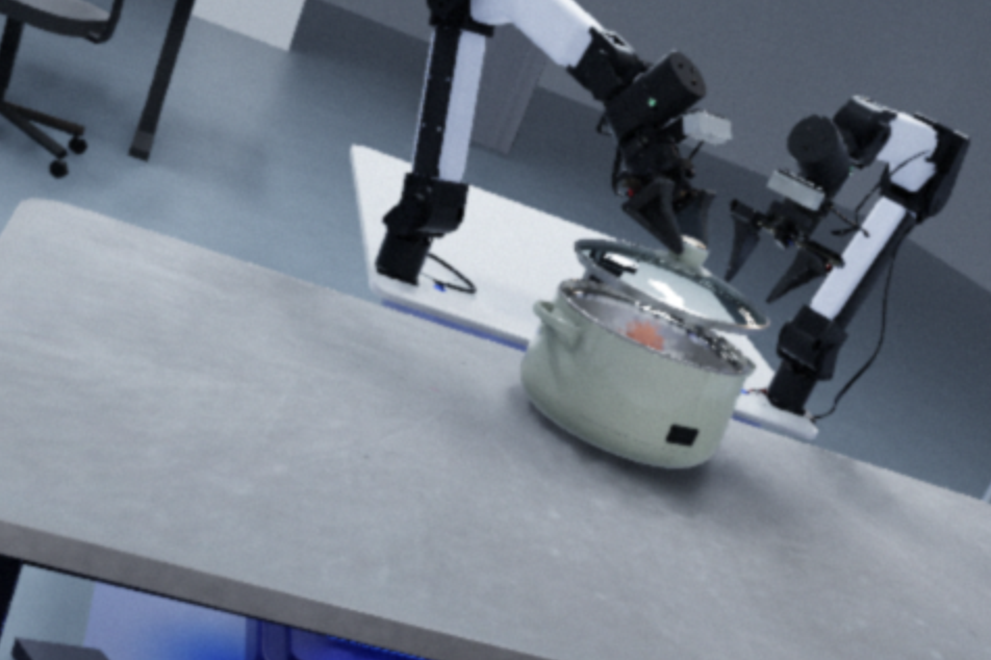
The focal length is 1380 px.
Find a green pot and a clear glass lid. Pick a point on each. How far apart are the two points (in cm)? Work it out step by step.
Green pot: at (623, 365), depth ≈ 146.8 cm
Clear glass lid: at (721, 302), depth ≈ 148.6 cm
Difference in the image plane ≈ 12.6 cm
Depth difference = 148.6 - 146.8 = 1.8 cm
Straight-line distance = √(difference in the image plane² + depth difference²) = √(12.6² + 1.8²) = 12.7 cm
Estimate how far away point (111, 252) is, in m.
1.480
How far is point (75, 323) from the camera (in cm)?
126.5
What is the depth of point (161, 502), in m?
1.020
